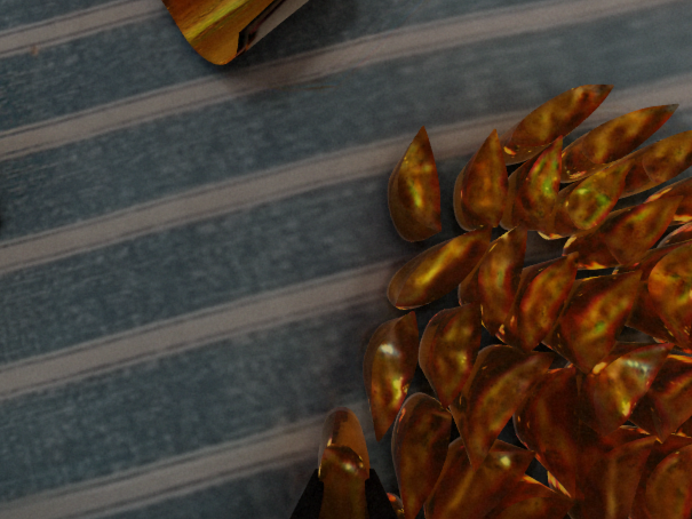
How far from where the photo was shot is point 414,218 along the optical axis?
5.56 inches

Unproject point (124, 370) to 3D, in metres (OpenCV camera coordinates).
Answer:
(-0.131, 0.066, 0.161)

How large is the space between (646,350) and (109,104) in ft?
1.123

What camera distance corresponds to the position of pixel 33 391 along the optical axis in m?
0.161

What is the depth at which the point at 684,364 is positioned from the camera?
135mm

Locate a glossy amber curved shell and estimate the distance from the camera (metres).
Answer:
[340,425], 0.101 metres

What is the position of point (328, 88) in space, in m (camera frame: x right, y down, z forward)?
(-0.011, -0.113, 0.182)

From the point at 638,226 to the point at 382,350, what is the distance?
147 mm

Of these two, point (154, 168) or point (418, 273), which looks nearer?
point (418, 273)

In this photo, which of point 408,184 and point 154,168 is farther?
point 154,168

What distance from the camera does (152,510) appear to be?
5.90 inches

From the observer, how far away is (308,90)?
182 millimetres

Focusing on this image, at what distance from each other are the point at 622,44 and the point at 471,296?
0.202m

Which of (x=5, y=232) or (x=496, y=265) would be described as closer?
(x=496, y=265)

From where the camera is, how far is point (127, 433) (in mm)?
156

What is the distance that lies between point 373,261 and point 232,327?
9.3 cm

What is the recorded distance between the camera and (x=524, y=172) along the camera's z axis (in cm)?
15.2

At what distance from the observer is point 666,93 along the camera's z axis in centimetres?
17.4
